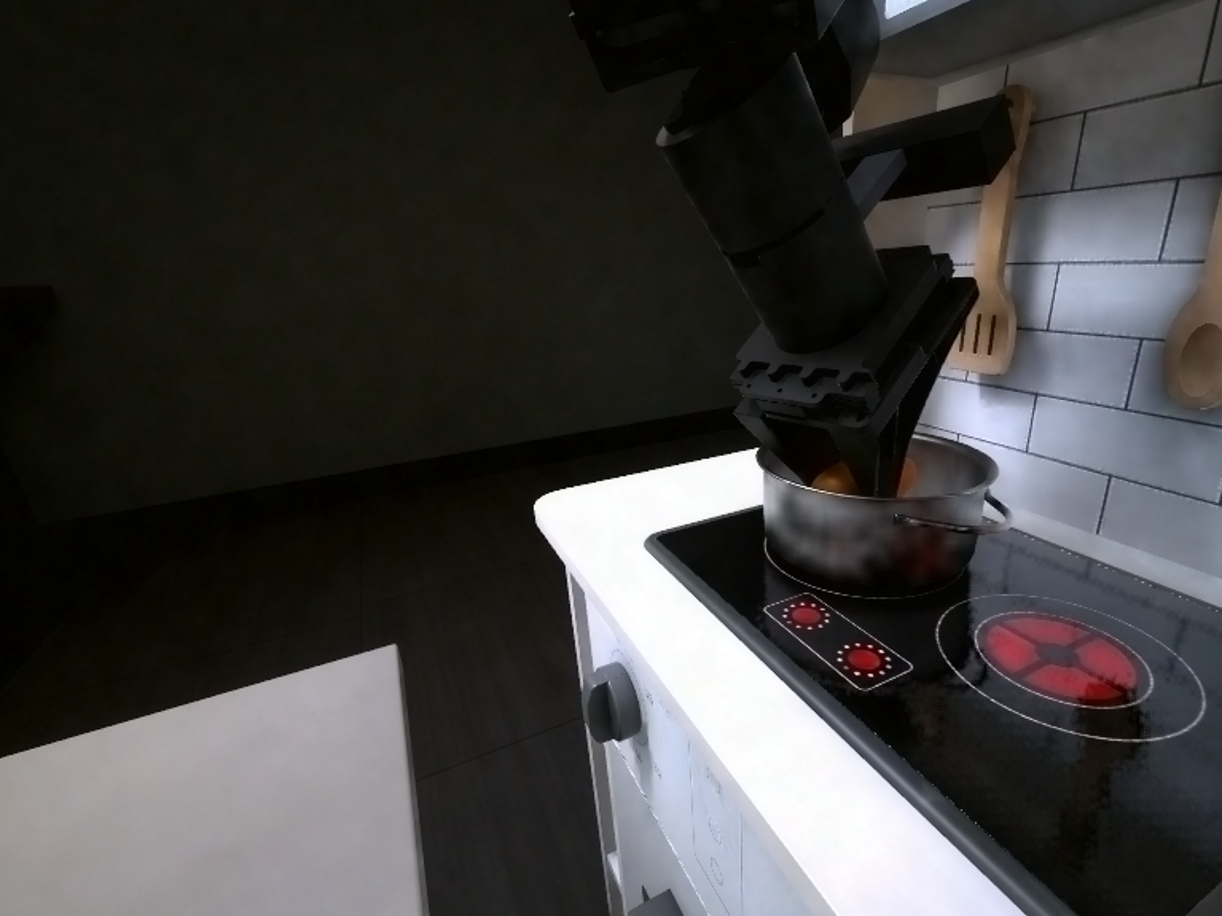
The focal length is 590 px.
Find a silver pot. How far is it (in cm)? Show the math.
Pixel: (829, 521)
Endpoints: (764, 522), (1000, 502)
Apparent size = √((1000 − 764)² + (522 − 502)²) = 237 px
Actual size ≈ 11.2 cm
Distance = focal length × actual size / apparent size = 590 × 11.2 / 237 = 27.9 cm
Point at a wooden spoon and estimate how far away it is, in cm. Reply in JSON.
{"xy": [1211, 352], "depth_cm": 26.2}
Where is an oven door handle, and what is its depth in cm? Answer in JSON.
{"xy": [666, 913], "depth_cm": 31.4}
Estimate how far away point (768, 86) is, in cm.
19.2
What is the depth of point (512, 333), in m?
2.088
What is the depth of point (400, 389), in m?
1.971
